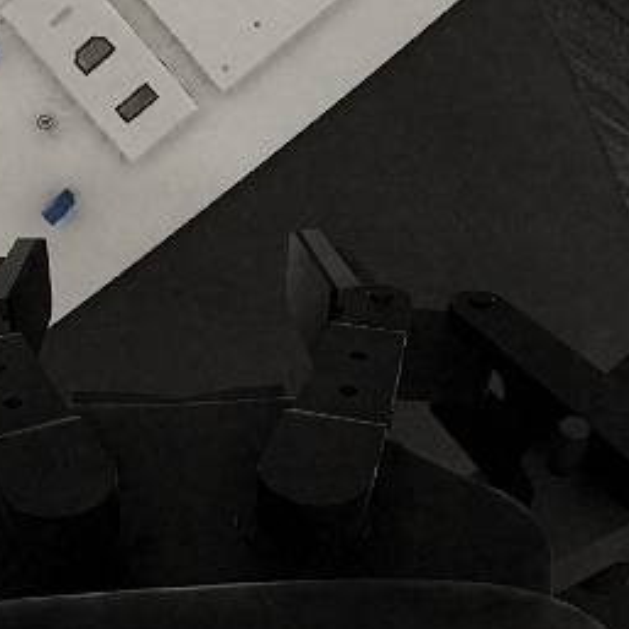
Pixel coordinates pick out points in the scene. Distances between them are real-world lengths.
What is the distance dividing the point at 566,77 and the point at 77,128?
32.4 cm

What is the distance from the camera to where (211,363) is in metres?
0.422

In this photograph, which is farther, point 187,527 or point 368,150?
point 368,150

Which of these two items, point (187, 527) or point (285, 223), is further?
point (285, 223)

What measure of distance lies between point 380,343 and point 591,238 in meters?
0.415

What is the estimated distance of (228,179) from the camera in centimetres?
35.5

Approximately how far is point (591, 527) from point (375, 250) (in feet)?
1.114

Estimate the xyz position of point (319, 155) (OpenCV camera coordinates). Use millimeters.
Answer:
(4, -96, 367)

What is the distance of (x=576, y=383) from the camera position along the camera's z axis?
9.2 cm

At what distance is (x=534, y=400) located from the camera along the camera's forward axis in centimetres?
9.5

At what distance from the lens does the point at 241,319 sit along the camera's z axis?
41.0 centimetres

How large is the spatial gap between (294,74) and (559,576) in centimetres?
31.4

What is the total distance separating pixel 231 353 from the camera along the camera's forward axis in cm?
42.2

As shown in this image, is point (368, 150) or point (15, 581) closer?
point (15, 581)

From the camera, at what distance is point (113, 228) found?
0.354 m

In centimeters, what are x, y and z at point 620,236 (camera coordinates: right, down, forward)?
(24.7, -4.7, 45.7)

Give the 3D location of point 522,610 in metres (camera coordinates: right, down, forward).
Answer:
(0.013, 0.018, 0.033)

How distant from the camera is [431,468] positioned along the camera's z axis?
77 mm

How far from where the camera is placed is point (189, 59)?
31.6cm

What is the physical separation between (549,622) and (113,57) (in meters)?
0.330

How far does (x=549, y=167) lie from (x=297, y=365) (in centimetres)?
22.4
